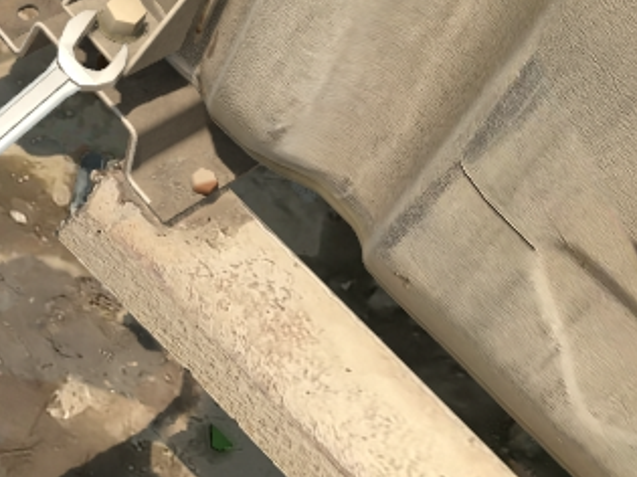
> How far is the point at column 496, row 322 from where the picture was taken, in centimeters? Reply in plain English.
It's 58.8 centimeters away.
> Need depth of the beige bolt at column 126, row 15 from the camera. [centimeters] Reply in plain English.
62.0 centimeters.
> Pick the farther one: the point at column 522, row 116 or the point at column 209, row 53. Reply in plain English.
The point at column 209, row 53 is the farther one.
